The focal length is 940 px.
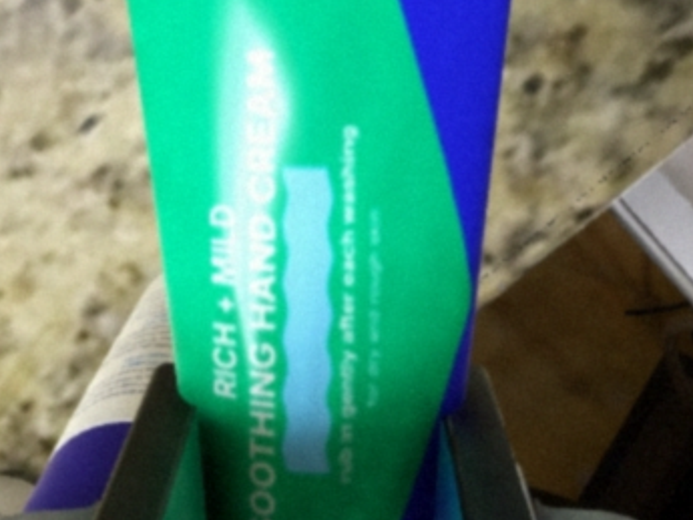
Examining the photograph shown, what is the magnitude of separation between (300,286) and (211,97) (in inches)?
0.81

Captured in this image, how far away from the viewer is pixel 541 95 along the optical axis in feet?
0.775

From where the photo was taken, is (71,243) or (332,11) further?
(71,243)

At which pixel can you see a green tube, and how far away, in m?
[314,31], 0.089 m

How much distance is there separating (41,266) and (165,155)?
172mm

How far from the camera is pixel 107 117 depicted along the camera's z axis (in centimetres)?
23.9

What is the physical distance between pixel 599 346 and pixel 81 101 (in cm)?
103.8

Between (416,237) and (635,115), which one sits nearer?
(416,237)

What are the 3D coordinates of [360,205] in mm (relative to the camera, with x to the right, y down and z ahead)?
(1, -5, 92)

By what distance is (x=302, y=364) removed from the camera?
9.5 centimetres

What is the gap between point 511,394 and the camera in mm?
1215

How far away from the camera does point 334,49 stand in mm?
89

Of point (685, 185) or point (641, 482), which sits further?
point (641, 482)

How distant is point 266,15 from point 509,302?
1.101m

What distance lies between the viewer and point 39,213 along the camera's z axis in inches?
9.79

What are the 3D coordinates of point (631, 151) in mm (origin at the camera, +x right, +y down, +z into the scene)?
(73, -28, 242)

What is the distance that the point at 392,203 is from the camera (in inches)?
3.61

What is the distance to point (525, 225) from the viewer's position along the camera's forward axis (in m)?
0.249
